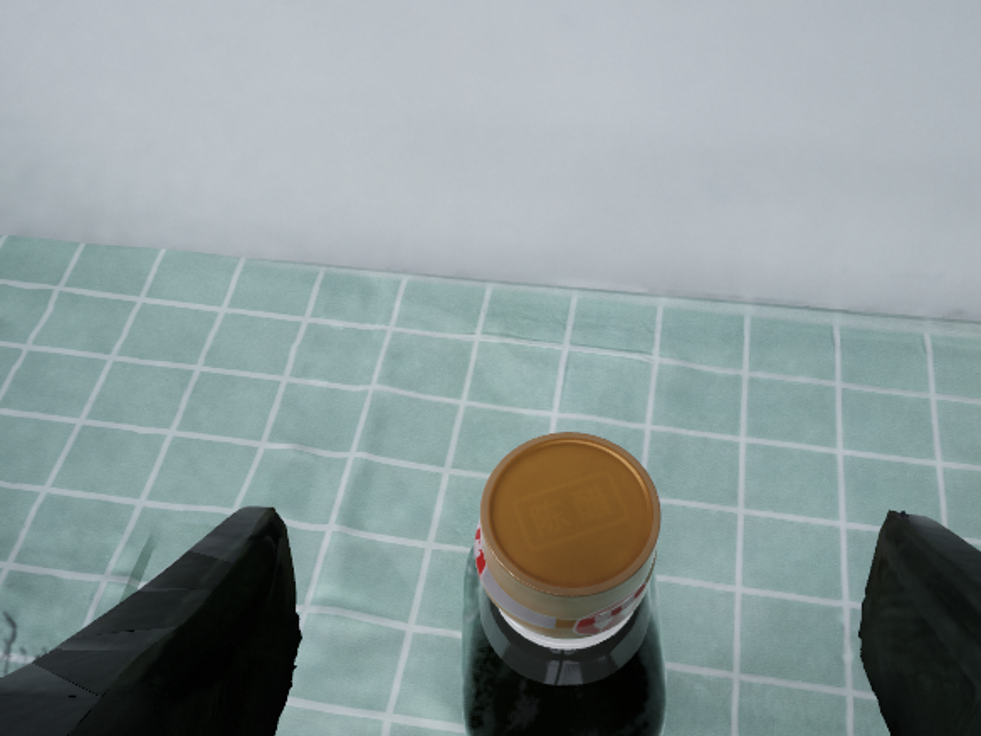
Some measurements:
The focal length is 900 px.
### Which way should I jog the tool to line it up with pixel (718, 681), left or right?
right

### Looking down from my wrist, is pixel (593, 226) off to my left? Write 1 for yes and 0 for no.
0

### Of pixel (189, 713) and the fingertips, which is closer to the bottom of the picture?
pixel (189, 713)

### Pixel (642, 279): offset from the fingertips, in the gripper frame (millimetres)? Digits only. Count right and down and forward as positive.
+45, +84, +380

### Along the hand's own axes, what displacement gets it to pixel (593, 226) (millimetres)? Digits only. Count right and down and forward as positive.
+17, +49, +361

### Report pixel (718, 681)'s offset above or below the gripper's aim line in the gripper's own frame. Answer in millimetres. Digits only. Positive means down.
+202

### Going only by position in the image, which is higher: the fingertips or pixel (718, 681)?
the fingertips

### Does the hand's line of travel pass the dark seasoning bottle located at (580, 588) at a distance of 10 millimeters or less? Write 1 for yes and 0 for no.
0

